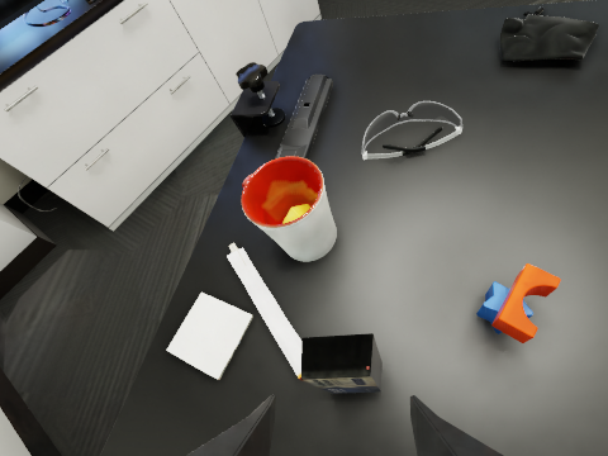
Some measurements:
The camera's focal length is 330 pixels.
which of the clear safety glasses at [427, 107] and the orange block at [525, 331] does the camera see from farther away the clear safety glasses
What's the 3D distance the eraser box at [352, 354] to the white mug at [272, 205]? 22.1 cm
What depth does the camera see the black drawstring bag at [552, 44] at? 44.4 cm
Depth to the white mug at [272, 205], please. 40.4 cm
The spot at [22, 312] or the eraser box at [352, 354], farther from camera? the spot at [22, 312]
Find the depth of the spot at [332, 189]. 46.2 cm
